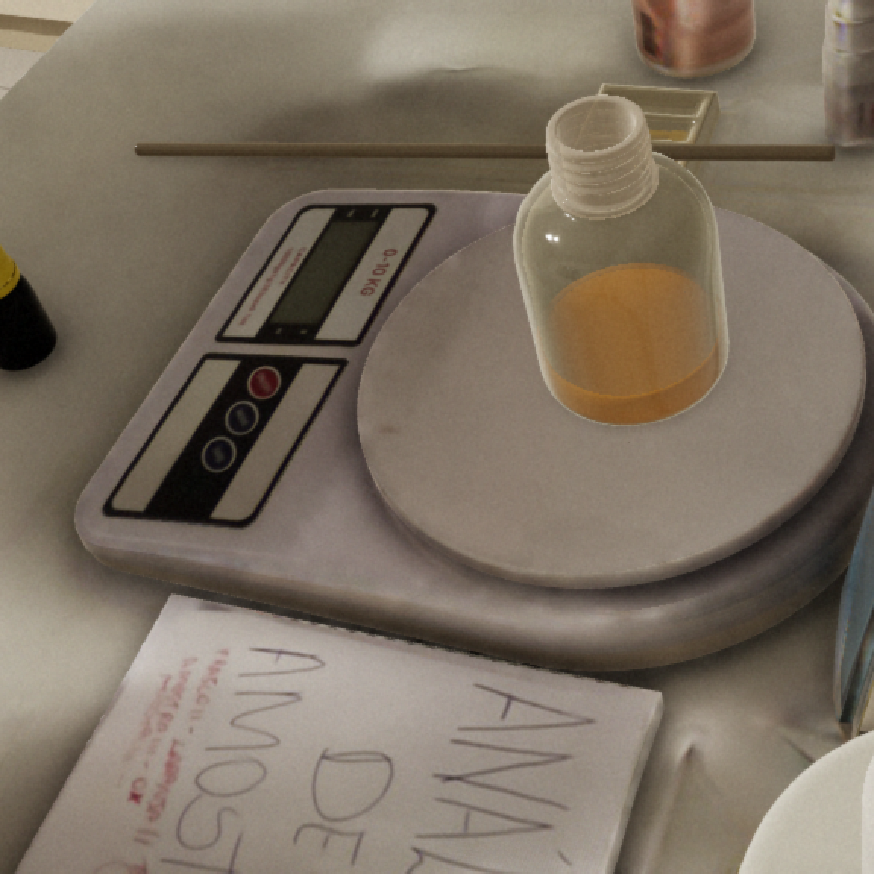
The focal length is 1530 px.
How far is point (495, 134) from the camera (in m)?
0.592
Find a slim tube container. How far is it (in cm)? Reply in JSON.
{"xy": [870, 81], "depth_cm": 52.7}
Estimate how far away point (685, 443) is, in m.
0.422
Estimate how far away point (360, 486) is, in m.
0.445
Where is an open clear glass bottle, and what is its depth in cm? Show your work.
Location: (618, 293)
Endpoints: (599, 94), (636, 426)
Size in the image = √((636 - 599)² + (426 - 94)²) = 334 px
True size ≈ 9.2 cm
Distance = focal length × true size / size in the image = 1530 × 9.2 / 334 = 42.1 cm
